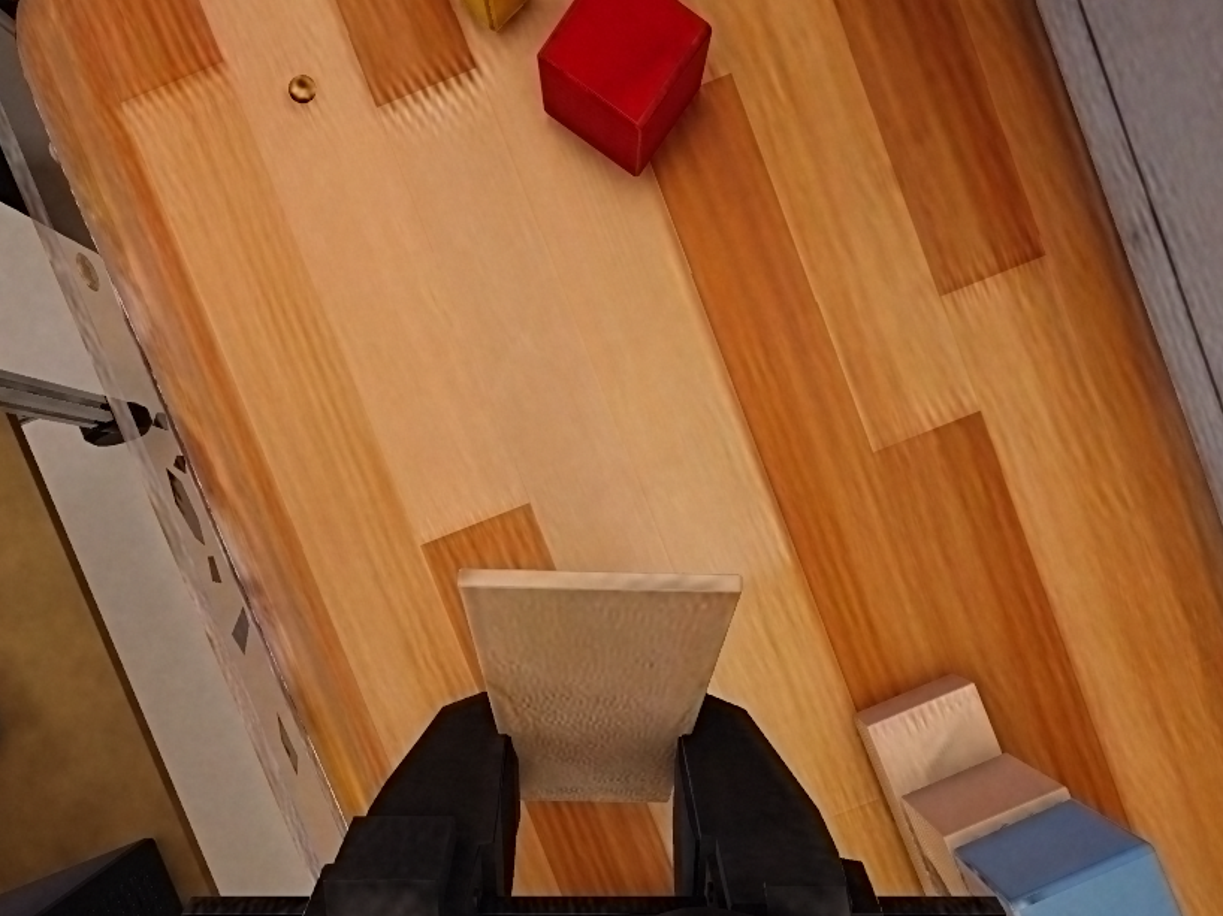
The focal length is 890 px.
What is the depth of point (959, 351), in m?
0.235
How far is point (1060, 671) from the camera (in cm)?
24.0
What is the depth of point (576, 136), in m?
0.231
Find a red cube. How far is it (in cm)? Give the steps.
Location: (624, 90)
Opposite edges: (559, 21), (685, 108)
Size in the image = √((685 - 559)² + (108 - 21)²) = 153 px
Physical size ≈ 3.8 cm
Depth = focal length · physical size / size in the image = 890 · 3.8 / 153 = 22.1 cm
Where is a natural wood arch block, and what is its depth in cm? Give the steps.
Location: (966, 800)
Opposite edges: (924, 851), (1068, 790)
Size in the image = √((1068 - 924)² + (851 - 790)²) = 156 px
Physical size ≈ 3.8 cm
Depth = focal length · physical size / size in the image = 890 · 3.8 / 156 = 21.7 cm
